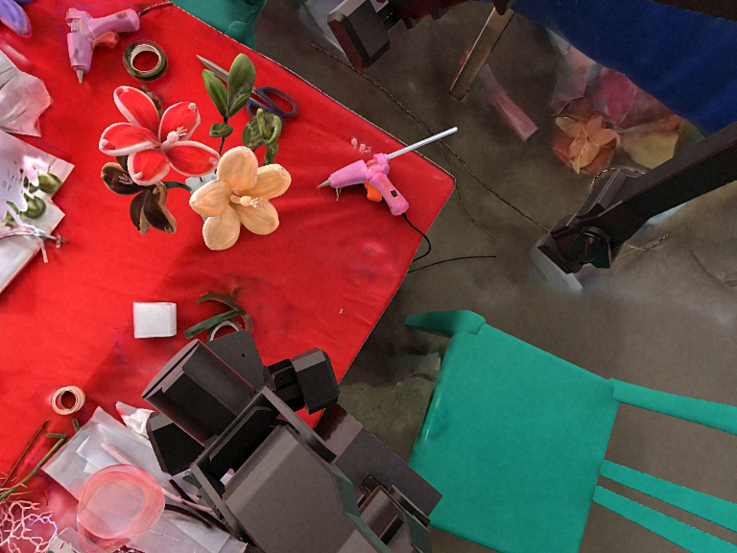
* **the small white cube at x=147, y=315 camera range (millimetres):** 654
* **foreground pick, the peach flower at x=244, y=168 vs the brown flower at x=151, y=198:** peach flower
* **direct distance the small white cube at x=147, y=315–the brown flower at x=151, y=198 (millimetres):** 173
